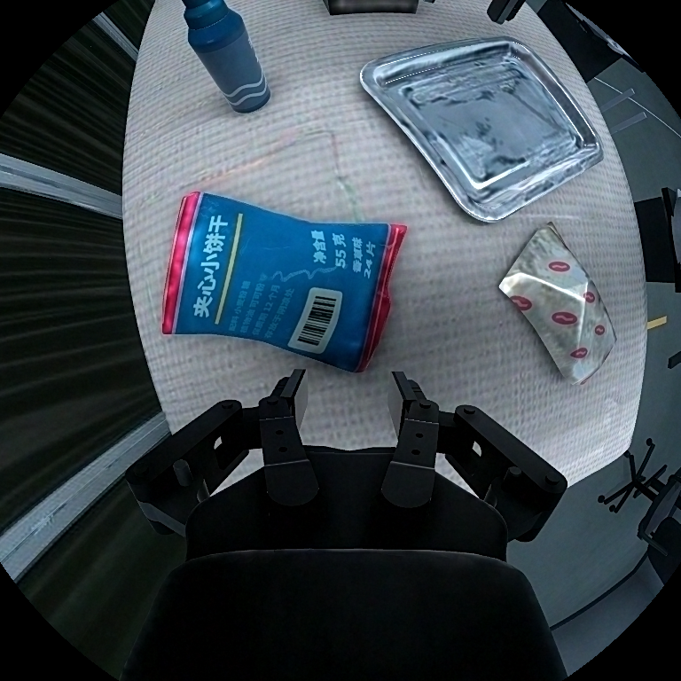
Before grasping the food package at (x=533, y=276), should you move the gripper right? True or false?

True.

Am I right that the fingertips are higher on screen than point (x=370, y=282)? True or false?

False.

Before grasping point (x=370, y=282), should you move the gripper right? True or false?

True.

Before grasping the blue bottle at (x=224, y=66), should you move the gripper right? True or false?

False.

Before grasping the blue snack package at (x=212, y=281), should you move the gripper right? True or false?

False.

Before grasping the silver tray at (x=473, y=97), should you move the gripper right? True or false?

True.

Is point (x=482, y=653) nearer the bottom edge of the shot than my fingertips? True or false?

True.

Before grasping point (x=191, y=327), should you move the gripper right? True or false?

False.

